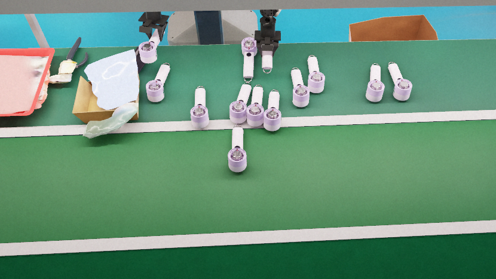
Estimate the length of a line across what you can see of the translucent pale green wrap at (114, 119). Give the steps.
Real size ≈ 21.2 cm
Edge pixels: (82, 136), (137, 108)
Size in pixels = √((137 - 82)² + (136 - 108)²) = 62 px
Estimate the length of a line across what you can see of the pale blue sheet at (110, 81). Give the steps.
Real size ≈ 18.4 cm
Edge pixels: (92, 88), (137, 73)
Size in pixels = √((137 - 92)² + (88 - 73)²) = 47 px
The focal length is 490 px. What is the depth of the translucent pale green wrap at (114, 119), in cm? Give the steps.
Depth = focal length × real size / size in pixels = 490 × 21.2 / 62 = 167.5 cm
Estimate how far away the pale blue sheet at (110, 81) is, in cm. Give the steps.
Depth = focal length × real size / size in pixels = 490 × 18.4 / 47 = 191.8 cm
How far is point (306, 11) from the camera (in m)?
3.290
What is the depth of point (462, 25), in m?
3.239
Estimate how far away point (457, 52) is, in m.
2.099
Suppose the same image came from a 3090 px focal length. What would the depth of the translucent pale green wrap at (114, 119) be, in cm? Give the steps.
Depth = focal length × real size / size in pixels = 3090 × 21.2 / 62 = 1056.6 cm
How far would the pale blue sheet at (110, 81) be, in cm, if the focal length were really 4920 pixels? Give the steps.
Depth = focal length × real size / size in pixels = 4920 × 18.4 / 47 = 1926.1 cm
